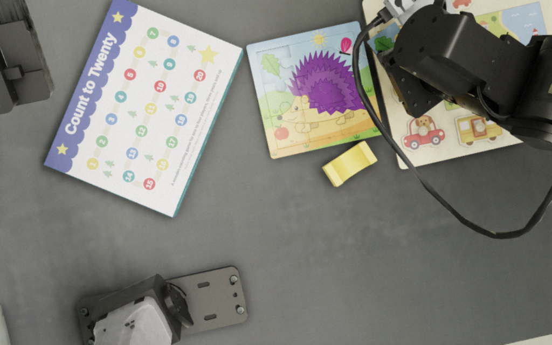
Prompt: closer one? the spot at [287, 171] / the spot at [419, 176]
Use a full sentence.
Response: Comparing the spot at [287, 171] with the spot at [419, 176], the nearer to the camera is the spot at [419, 176].

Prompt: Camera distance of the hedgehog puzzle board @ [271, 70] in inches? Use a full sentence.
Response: From the viewpoint of this photo, the hedgehog puzzle board @ [271, 70] is 29.7 inches away.

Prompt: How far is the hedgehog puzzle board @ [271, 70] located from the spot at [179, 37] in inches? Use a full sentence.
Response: A straight line from the hedgehog puzzle board @ [271, 70] to the spot at [179, 37] would be 4.7 inches long.

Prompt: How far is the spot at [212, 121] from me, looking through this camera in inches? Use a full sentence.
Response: From the lens, the spot at [212, 121] is about 28.4 inches away.

